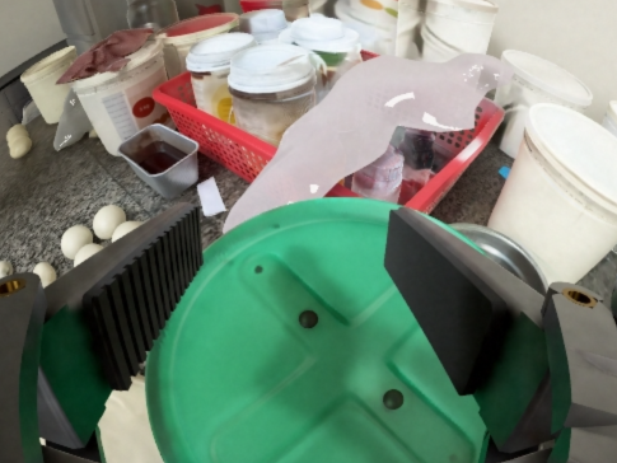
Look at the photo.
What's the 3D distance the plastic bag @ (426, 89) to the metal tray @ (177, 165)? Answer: about 32.7 cm
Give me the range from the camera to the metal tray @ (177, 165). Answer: about 41.7 cm
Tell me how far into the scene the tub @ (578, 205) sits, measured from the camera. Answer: about 23.6 cm
